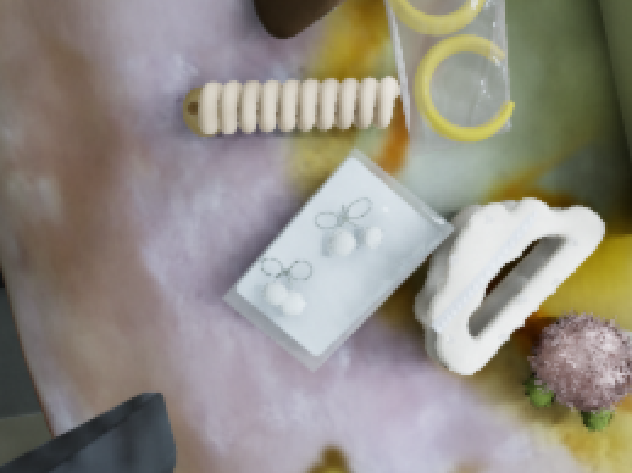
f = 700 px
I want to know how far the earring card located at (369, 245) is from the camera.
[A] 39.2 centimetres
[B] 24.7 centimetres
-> B
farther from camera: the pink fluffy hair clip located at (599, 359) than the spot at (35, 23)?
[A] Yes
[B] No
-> B
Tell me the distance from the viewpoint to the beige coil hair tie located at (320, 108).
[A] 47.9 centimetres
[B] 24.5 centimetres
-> B
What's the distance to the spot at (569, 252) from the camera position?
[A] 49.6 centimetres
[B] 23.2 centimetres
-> B
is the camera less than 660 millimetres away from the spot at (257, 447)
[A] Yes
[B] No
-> A
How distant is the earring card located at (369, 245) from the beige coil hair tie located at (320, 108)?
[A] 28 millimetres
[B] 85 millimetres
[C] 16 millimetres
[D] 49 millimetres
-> D
